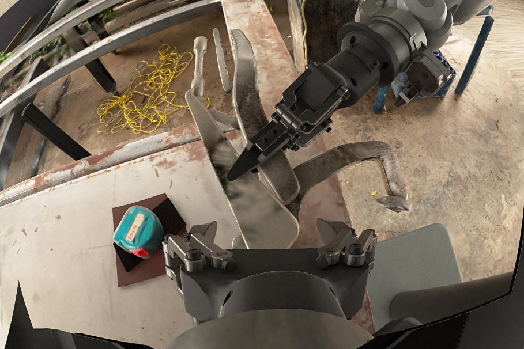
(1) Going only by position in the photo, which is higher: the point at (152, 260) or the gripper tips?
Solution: the gripper tips
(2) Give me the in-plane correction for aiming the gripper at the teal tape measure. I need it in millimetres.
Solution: 159 left and 44 down
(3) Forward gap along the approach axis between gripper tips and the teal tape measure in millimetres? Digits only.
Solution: 65
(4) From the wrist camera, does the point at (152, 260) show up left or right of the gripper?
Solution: left
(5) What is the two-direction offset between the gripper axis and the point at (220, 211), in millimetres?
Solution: 55 left and 20 down
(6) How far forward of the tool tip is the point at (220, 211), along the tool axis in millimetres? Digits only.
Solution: 105
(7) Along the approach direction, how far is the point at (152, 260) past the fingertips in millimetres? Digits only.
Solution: 81
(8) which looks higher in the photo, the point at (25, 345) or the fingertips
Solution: the fingertips
